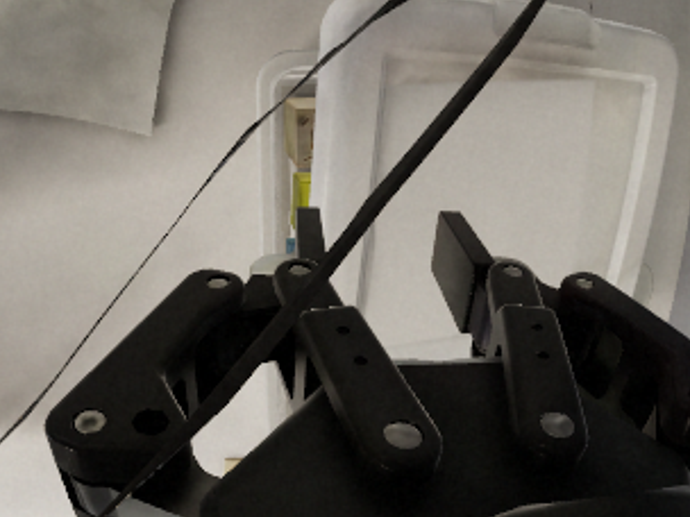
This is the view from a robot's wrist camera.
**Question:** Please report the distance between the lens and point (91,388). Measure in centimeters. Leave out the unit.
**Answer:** 8.4

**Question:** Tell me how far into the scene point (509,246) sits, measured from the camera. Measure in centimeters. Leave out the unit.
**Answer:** 27.3

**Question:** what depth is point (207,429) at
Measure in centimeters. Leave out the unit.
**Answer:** 42.0

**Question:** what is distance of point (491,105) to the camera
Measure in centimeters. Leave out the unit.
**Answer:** 23.5

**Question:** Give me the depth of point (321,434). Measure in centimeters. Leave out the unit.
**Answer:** 8.5

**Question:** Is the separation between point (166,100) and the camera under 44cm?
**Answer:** yes

